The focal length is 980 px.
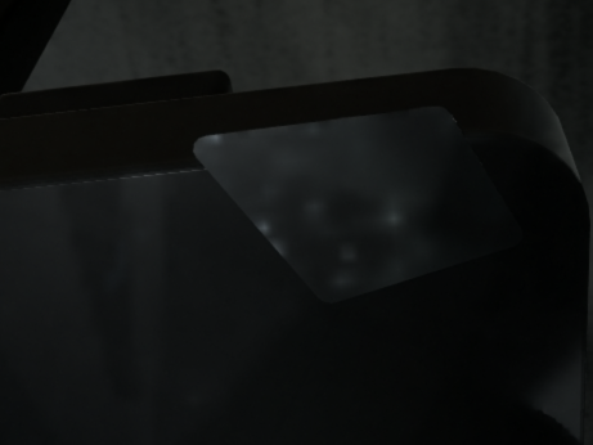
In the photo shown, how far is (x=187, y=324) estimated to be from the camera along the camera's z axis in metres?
0.135

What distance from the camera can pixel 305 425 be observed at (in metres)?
0.146

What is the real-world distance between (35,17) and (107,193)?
0.583m

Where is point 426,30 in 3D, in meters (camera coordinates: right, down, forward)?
(0.145, -0.214, 1.083)

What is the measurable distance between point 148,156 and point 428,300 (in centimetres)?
4.2

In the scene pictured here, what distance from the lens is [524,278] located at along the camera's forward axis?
5.05 inches

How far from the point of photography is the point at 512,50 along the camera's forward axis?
3.593 feet

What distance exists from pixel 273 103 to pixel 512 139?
3.2cm

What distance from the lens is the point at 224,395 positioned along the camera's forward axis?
0.143 metres

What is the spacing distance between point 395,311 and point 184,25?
0.991 metres

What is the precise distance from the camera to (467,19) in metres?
1.074

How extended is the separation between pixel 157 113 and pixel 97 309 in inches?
1.09

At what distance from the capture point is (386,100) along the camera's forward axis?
125 millimetres

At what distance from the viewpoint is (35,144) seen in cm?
13.0

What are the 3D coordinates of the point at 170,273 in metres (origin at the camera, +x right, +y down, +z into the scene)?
(-0.017, 0.007, 0.130)

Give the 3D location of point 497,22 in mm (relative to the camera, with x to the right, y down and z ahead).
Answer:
(223, -222, 1075)

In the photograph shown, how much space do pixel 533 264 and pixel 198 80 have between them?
5.6 centimetres

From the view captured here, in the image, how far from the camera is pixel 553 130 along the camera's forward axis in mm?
124
